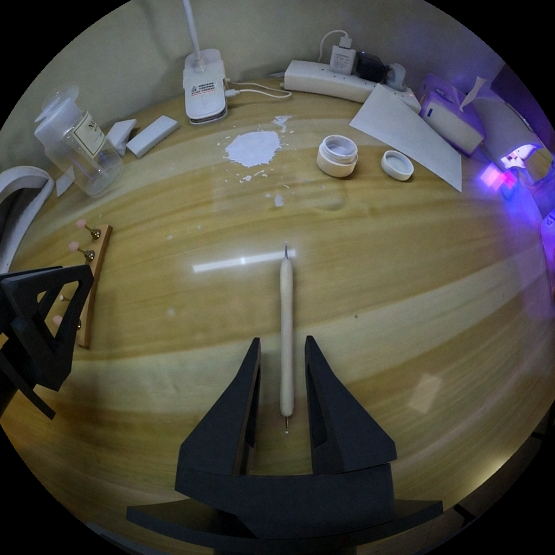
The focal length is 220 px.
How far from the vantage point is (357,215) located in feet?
0.528

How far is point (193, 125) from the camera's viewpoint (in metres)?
0.194

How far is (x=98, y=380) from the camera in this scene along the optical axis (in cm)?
12.4

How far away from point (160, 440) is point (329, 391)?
14.1 centimetres

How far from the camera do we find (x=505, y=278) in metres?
0.146

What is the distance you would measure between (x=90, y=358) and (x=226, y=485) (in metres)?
0.172

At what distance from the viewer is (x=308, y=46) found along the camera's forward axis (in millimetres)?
188

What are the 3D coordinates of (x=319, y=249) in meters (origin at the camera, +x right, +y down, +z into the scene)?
(0.030, -0.021, 0.153)

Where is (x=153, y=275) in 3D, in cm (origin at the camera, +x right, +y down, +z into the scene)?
(-9.6, -0.2, 14.8)

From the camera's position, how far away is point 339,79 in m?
0.186

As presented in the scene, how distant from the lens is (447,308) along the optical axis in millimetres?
140

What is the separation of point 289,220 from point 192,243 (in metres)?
0.076

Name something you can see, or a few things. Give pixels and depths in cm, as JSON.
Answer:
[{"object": "white jar", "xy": [339, 158], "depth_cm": 15.1}, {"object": "white power strip", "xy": [312, 73], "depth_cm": 18.8}, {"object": "white desk lamp", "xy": [207, 109], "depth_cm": 18.0}, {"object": "clear plastic bottle", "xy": [73, 143], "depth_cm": 10.1}, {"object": "white dotting pen", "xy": [285, 389], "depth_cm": 12.0}, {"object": "white paper sheet", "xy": [398, 123], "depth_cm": 19.0}]

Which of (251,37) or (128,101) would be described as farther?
(128,101)

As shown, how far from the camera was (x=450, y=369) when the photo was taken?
0.416 feet

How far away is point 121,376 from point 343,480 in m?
0.167

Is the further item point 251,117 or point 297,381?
point 251,117

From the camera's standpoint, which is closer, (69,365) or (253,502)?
(253,502)
